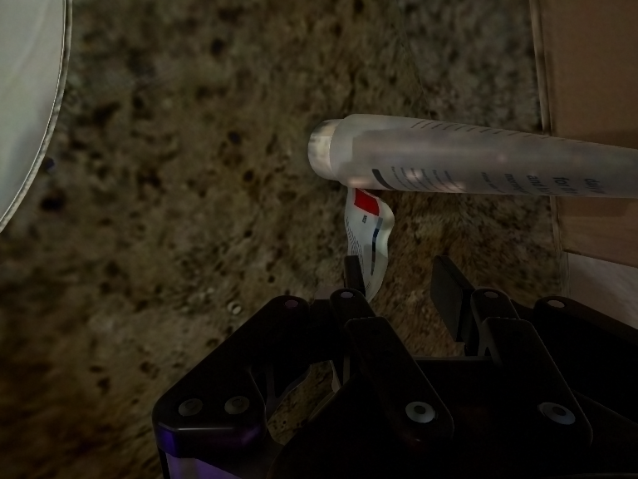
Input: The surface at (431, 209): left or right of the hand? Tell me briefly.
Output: Going by the photo, right.
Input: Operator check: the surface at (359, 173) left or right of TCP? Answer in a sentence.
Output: That's left.
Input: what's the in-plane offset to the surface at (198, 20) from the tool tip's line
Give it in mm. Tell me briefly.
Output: 88 mm left and 110 mm up.
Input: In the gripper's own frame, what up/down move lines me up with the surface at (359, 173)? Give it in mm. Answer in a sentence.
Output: It's 43 mm up.
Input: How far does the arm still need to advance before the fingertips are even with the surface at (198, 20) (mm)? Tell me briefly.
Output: Around 24 mm forward.
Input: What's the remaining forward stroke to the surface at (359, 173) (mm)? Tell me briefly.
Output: Approximately 23 mm.
